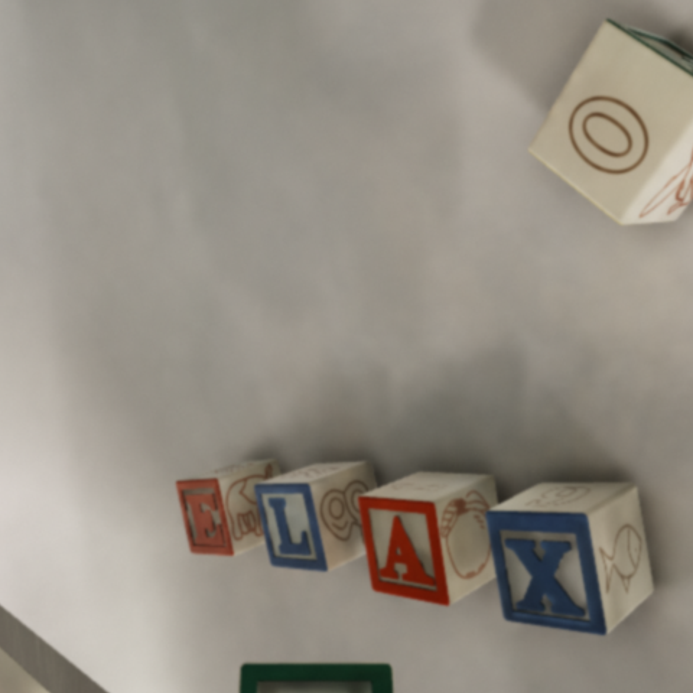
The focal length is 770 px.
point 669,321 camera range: 7.6 inches.
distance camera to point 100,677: 17.8 inches.
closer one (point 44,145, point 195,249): Point 195,249.
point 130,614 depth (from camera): 16.2 inches.
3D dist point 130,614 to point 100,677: 2.8 inches.
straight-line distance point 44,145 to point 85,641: 11.4 inches.
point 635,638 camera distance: 8.3 inches.
